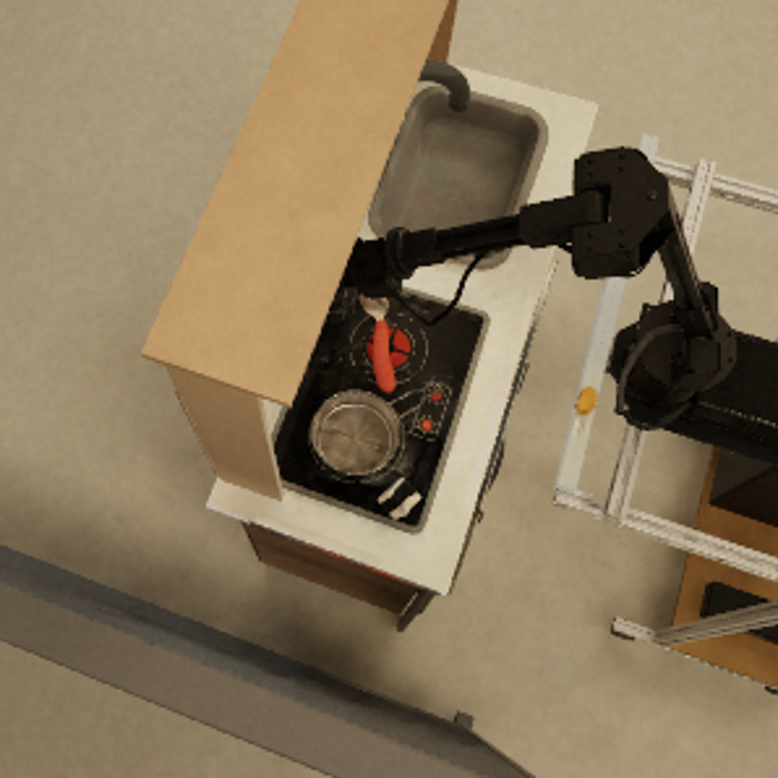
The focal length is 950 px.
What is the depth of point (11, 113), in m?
2.084
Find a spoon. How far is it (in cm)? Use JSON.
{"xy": [379, 338], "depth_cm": 110.3}
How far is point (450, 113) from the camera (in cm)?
127.6
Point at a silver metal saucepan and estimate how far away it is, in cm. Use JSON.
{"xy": [351, 419], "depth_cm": 108.5}
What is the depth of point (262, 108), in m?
0.733
